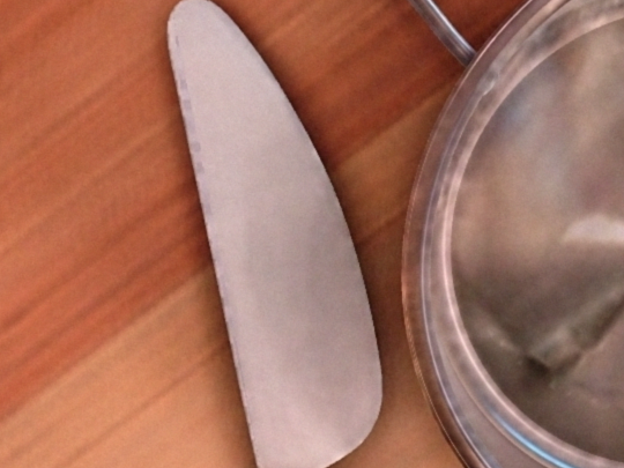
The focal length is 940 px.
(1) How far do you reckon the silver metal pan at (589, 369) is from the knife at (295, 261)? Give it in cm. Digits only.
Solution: 5.4
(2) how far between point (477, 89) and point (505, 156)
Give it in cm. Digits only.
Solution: 3.0
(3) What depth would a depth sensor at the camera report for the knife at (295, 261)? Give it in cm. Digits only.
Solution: 15.4
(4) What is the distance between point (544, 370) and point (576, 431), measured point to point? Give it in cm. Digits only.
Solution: 1.2
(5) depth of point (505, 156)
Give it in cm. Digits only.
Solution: 15.6
